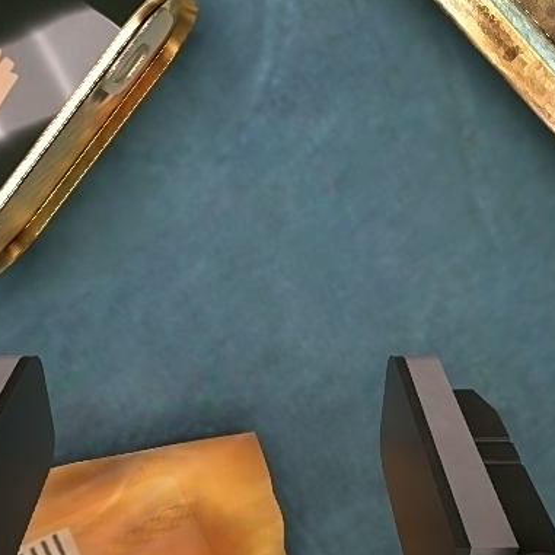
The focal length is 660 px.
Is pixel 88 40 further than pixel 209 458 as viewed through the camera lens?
No

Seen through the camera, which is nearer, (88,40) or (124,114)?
(88,40)

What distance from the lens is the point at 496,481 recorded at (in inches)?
3.35

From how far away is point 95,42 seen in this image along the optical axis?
146mm

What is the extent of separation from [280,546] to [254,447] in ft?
0.116

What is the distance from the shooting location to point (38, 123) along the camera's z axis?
149 mm

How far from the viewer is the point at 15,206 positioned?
0.578 ft

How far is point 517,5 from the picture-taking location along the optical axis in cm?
19.4

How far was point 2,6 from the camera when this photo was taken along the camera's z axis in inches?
5.68

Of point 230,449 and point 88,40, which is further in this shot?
point 230,449

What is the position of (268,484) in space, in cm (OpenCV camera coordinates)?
(-0.3, 6.5, 21.0)

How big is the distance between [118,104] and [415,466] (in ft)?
0.483

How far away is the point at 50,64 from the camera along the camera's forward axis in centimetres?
14.7

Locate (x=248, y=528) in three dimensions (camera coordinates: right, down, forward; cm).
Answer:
(-0.9, 7.7, 20.8)

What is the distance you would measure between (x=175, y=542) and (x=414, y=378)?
13.3 cm

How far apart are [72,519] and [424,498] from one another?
15.5 centimetres

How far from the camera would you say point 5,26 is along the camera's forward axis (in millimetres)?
145

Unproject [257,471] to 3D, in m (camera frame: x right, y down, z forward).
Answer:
(-0.006, 0.060, 0.209)

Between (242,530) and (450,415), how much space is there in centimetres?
13.6

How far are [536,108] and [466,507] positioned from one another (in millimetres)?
140

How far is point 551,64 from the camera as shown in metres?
0.185
